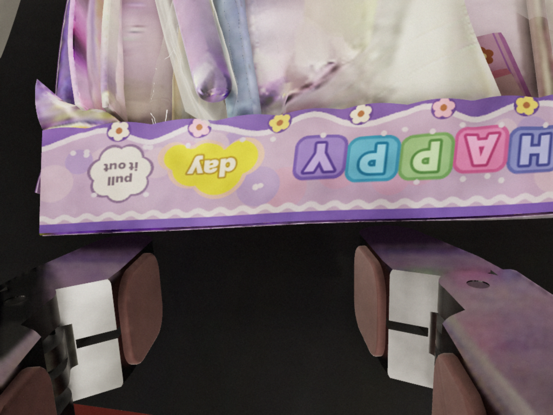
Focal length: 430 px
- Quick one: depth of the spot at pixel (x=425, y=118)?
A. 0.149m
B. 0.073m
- A
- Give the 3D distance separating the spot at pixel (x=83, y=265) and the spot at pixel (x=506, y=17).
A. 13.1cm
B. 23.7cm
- B
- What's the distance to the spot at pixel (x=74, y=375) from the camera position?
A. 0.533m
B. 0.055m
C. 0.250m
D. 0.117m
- D
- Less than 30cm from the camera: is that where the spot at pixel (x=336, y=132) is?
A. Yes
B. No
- A
